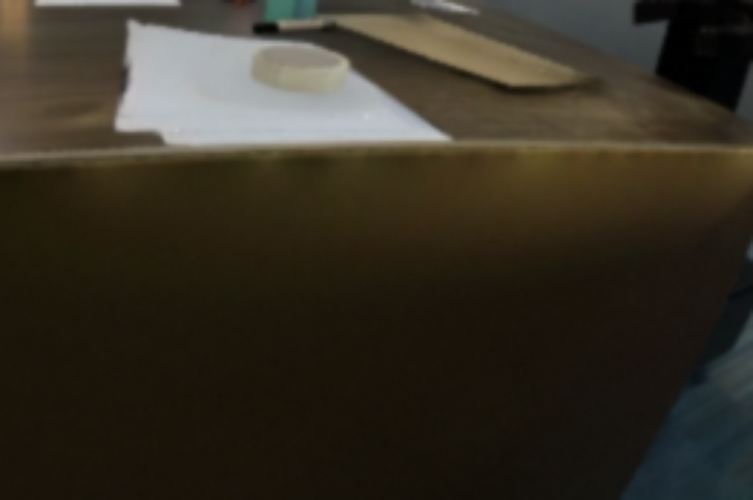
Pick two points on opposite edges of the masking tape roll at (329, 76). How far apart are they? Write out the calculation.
Physical size ≈ 8.9 cm
Edge pixels: (253, 63), (347, 75)
Size in the image = √((347 - 253)² + (75 - 63)²) = 95 px
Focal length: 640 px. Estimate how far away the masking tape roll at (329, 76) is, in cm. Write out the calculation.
Distance = focal length × physical size / size in the image = 640 × 8.9 / 95 = 60.0 cm
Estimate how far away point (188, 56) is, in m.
0.626
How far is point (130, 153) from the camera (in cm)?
35.9
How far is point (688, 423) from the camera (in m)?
1.310
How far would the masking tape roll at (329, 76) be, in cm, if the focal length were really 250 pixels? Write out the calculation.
Distance = focal length × physical size / size in the image = 250 × 8.9 / 95 = 23.4 cm
